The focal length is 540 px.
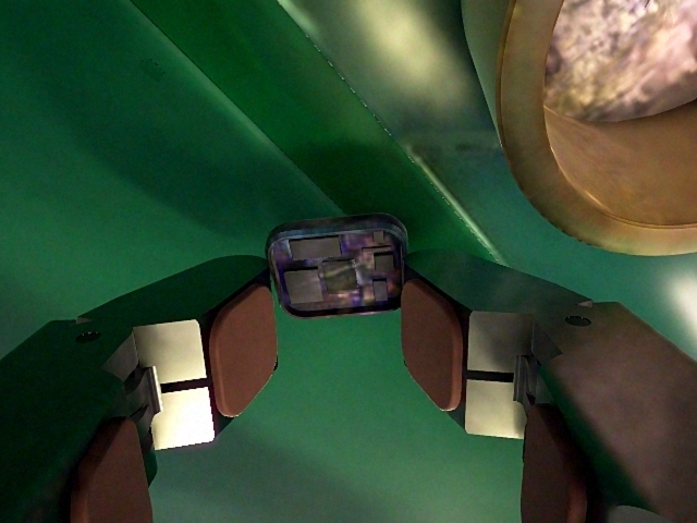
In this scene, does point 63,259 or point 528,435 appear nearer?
point 528,435

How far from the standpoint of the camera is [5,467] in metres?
0.08

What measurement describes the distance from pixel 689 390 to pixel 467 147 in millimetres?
105

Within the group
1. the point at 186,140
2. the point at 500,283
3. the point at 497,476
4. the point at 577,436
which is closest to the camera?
the point at 577,436

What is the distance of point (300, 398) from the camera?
0.879 feet

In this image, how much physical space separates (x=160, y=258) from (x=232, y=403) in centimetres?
9.1

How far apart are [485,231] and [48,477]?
15.7cm

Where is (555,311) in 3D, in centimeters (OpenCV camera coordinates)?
(4.5, 1.1, 11.8)

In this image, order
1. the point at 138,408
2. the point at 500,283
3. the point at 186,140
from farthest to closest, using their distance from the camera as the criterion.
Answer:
1. the point at 186,140
2. the point at 500,283
3. the point at 138,408

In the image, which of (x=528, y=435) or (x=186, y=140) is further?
(x=186, y=140)

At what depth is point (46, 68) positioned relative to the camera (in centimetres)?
16.0

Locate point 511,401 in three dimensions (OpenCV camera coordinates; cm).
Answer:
(3.8, 3.3, 12.8)

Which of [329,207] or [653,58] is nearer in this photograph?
[653,58]

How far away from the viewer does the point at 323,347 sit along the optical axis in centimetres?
24.3

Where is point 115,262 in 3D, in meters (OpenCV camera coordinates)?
(-0.089, 0.000, 0.209)

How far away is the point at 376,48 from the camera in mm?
153

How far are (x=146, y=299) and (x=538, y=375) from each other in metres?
0.09

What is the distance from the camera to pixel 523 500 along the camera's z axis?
10.0 centimetres

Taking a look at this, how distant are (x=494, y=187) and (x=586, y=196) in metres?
0.06

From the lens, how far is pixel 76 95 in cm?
16.6

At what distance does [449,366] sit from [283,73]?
95 mm

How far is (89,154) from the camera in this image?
0.18 metres

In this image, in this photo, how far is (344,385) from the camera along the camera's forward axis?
0.26 meters
